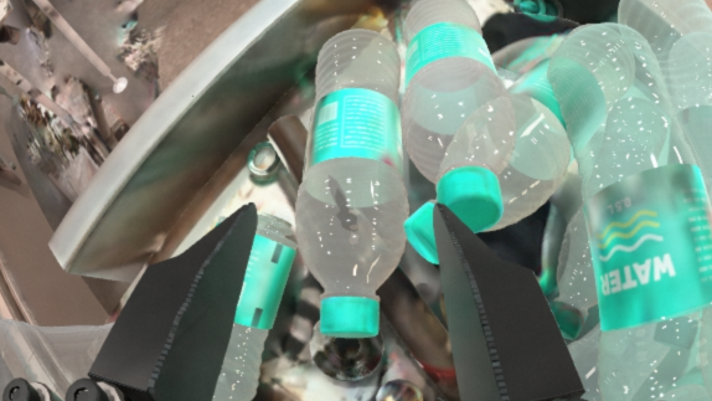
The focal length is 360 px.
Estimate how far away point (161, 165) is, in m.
0.216
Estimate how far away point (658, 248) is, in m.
0.113
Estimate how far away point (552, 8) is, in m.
0.339
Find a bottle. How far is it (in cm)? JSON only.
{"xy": [351, 226], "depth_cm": 17.3}
